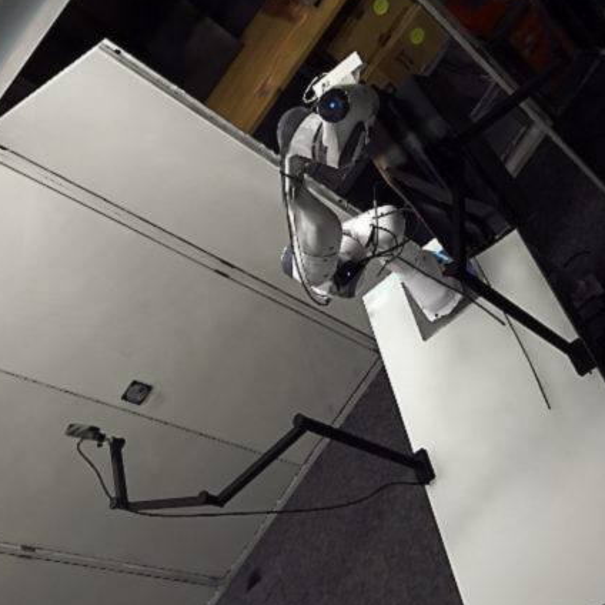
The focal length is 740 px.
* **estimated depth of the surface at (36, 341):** 2.7 meters
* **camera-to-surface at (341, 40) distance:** 2.7 meters
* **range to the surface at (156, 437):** 3.1 meters
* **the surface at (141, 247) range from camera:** 2.7 meters
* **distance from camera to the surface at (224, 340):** 3.0 meters
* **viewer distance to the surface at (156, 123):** 2.1 meters
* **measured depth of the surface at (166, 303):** 2.8 meters
